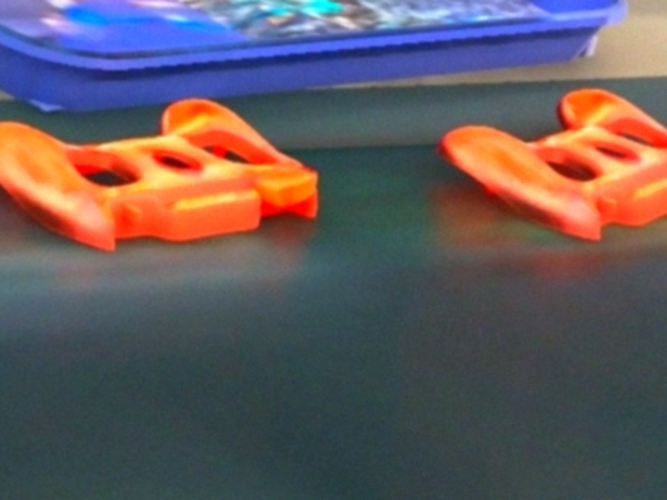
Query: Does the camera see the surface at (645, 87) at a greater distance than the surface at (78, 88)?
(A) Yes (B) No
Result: A
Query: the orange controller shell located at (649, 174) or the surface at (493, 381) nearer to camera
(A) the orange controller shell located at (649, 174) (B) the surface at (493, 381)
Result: B
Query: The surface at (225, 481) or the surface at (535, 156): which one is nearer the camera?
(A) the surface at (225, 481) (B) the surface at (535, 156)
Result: A
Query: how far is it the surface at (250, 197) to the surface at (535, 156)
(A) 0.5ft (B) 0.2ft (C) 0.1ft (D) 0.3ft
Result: A
